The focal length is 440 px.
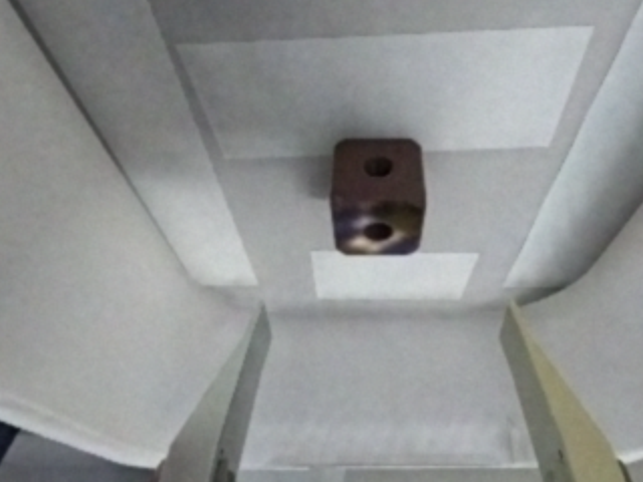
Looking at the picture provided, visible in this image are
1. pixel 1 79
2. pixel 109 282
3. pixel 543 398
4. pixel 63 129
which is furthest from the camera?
pixel 109 282

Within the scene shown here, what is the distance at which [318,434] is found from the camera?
10.42 inches

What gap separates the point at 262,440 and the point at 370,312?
10.6cm

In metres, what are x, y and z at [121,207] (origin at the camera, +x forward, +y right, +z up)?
(0.206, -0.085, 0.013)

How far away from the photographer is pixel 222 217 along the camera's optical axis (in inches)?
8.82

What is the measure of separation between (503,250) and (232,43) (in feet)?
0.547

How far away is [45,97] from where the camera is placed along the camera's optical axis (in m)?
0.163

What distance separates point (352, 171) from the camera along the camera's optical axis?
0.537ft

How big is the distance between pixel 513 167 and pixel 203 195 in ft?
0.460

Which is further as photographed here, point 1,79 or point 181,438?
point 1,79

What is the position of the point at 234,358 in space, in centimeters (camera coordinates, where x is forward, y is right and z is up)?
(12.5, -2.3, -3.4)

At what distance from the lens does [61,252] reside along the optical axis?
173 mm

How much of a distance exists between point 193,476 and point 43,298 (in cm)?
10.1

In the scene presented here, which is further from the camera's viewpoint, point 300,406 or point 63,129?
point 300,406

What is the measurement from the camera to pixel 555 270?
242 millimetres

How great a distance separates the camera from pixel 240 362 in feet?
0.407

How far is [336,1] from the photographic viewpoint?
0.136 meters
